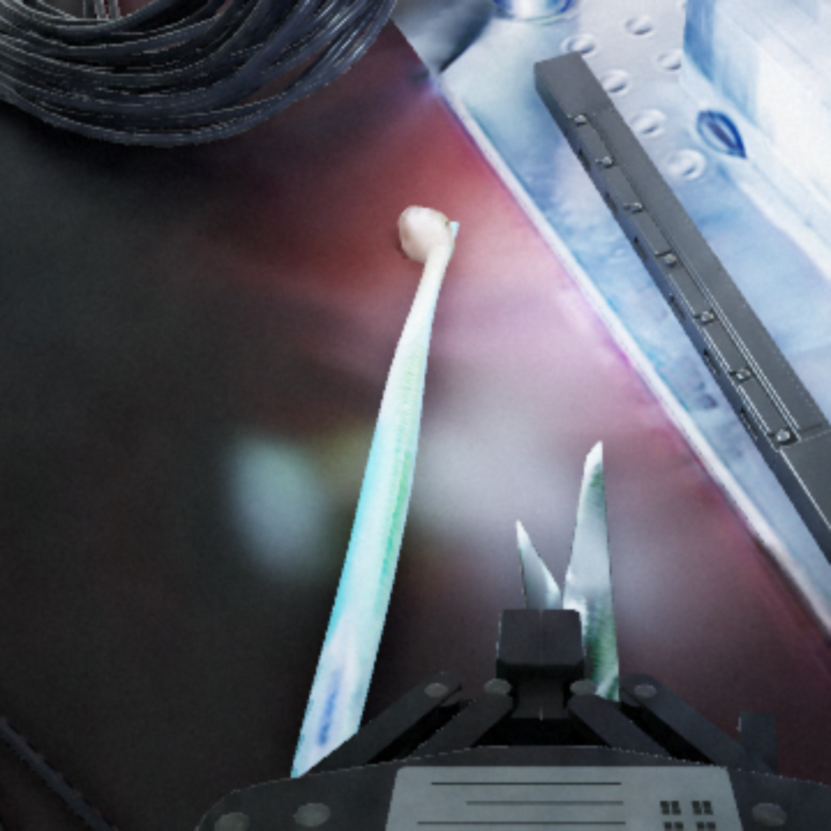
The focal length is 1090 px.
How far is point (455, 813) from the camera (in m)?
0.143
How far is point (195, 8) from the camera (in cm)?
37.0
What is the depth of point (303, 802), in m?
0.146
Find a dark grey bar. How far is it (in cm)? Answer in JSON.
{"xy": [765, 372], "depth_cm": 30.8}
